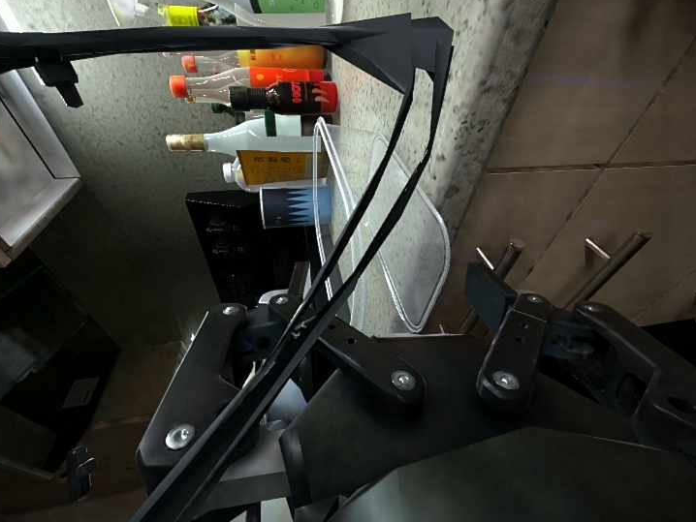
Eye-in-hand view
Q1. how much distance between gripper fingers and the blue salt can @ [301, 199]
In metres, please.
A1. 0.426

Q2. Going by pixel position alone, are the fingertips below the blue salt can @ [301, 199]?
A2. yes

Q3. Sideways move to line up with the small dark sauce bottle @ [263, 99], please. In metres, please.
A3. left 0.132

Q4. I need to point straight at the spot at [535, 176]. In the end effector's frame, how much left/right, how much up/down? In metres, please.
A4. right 0.129, up 0.044

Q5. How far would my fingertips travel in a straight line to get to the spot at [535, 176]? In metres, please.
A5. 0.154

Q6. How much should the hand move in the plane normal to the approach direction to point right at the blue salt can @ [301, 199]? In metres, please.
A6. left 0.095, down 0.043

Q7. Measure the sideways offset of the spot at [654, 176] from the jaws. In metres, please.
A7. right 0.250

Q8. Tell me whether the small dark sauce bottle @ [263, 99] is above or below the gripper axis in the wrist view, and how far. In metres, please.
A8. up 0.124

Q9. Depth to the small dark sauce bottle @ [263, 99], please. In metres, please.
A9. 0.416

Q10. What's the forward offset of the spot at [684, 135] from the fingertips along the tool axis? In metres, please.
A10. 0.077

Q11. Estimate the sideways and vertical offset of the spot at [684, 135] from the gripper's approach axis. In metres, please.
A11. right 0.245, up 0.075

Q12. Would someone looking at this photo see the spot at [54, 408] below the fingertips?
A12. yes

